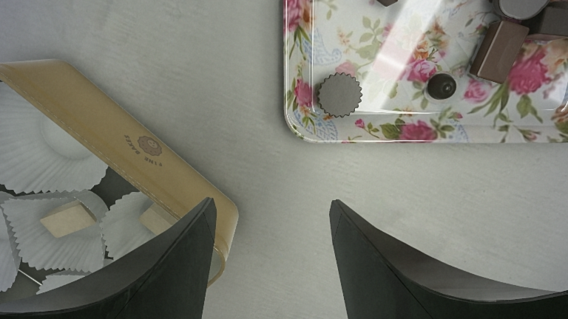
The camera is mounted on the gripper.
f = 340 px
By my estimate, the dark round chocolate located at 340,102 is 8.7 inches from the camera.
By my estimate, the tiny dark chocolate located at 445,86 is 8.6 inches from the camera.
By my estimate, the point at 418,126 is 9.2 inches from the camera.
By my estimate, the point at 316,29 is 8.7 inches from the camera.
By my estimate, the brown bar chocolate located at 505,35 is 8.2 inches from the camera.
By my estimate, the point at 472,280 is 2.6 inches from the camera.
Measured from the camera, the cream bar chocolate located at 75,215 is 9.7 inches away.
The vector from the dark round chocolate located at 340,102 to the tiny dark chocolate located at 445,86 has a length of 2.7 inches.
